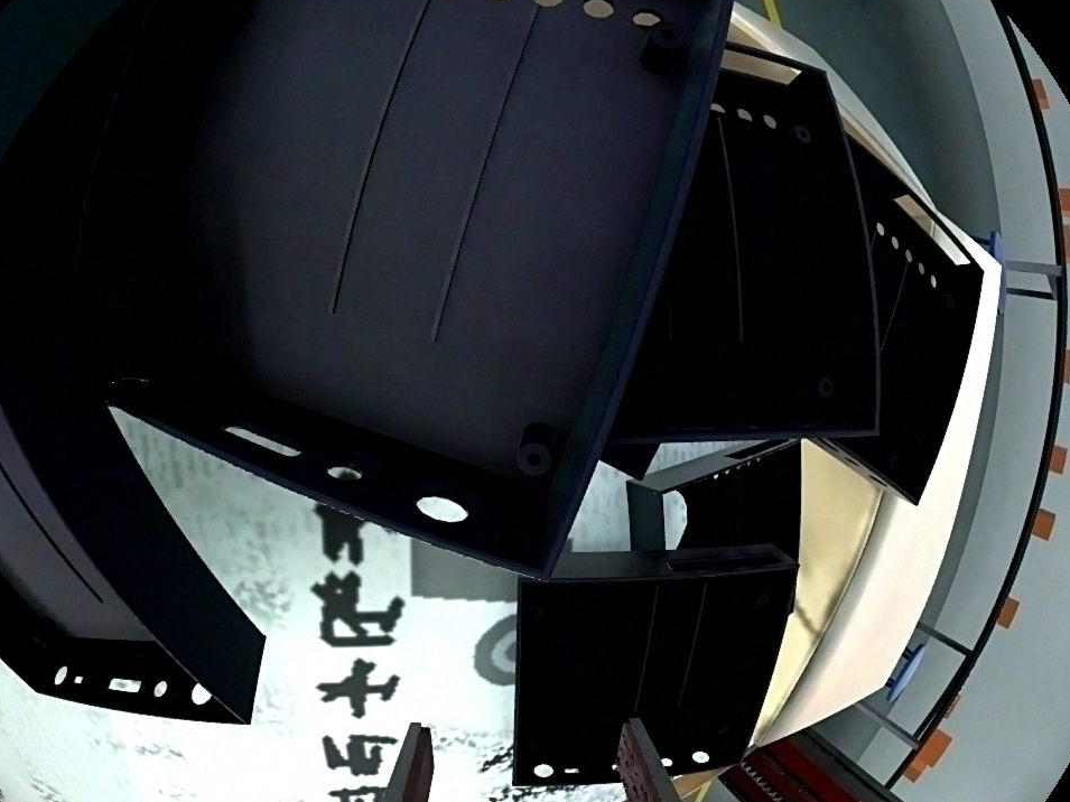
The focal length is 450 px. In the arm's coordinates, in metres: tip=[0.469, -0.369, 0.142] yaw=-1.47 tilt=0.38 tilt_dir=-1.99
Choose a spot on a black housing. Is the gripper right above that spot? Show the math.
Black housing: pixel (714, 631)
Where the gripper would land: (478, 654)
Offset right in the picture ≈ 0.095 m
Offset up in the picture ≈ 0.004 m
Picture right, in the arm's axes = (cos(yaw), sin(yaw)) = (cos(-1.47), sin(-1.47)) = (0.101, -0.995)
Picture up, in the arm's axes = (-sin(yaw), cos(yaw)) = (0.995, 0.101)
Move = offset right * picture right + offset up * picture up = 0.095 * (0.101, -0.995) + 0.004 * (0.995, 0.101) = (0.014, -0.094) m
Target = tip + move = (0.469, -0.369) + (0.014, -0.094) = (0.483, -0.463) m
Distance to move = sqrt(0.014^2 + (-0.094)^2) = 0.095 m
Lined up (within 0.02 m)? 0.095 >= 0.02, so no
